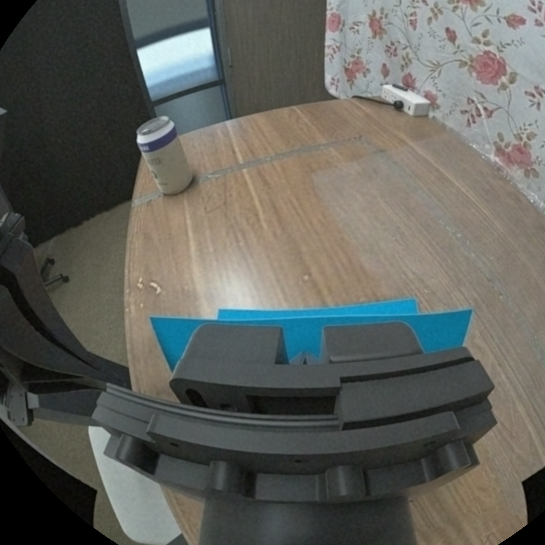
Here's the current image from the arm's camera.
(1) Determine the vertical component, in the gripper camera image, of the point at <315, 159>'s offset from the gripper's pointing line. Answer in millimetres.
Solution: 90 millimeters up relative to the gripper axis.
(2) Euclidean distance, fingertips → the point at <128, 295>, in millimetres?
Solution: Close to 261 millimeters.
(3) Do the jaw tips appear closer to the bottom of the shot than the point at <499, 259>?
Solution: Yes.
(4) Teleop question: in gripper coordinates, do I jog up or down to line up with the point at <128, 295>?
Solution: In gripper coordinates, pointing straight at the point at <128, 295> requires the gripper to move down.
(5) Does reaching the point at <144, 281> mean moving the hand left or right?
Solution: Pretty sure it's left.
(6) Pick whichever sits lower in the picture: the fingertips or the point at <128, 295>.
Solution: The fingertips are lower in the picture.
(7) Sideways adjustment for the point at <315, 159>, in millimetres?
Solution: Probably 22 millimeters to the right.
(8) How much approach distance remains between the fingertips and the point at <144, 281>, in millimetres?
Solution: Approx. 129 millimeters.
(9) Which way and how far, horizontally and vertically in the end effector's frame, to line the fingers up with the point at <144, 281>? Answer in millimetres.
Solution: It's 211 millimeters to the left and 31 millimeters down in the gripper's frame.
